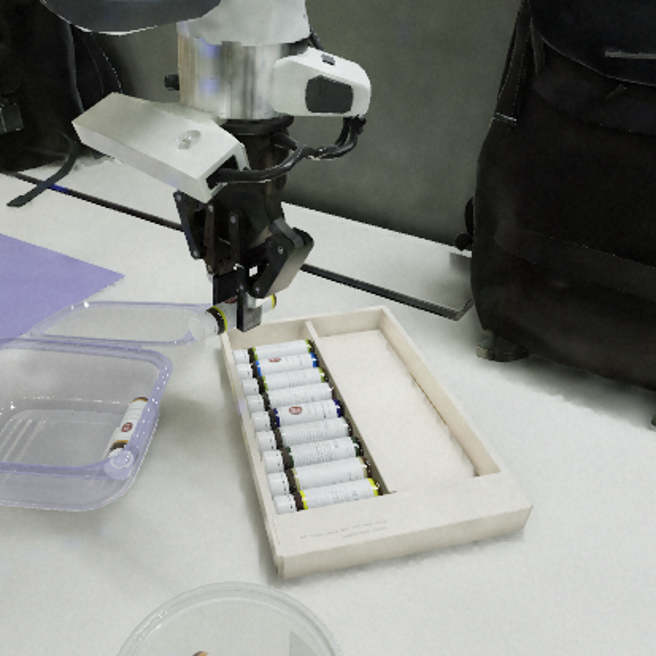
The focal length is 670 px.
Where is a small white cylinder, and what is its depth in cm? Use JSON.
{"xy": [351, 450], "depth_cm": 52.7}
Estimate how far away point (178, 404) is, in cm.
62.0
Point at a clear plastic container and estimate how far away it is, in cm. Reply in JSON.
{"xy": [0, 431], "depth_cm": 59.2}
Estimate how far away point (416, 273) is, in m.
0.83
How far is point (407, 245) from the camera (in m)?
0.90
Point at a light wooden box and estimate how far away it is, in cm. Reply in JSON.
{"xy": [394, 386], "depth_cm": 63.1}
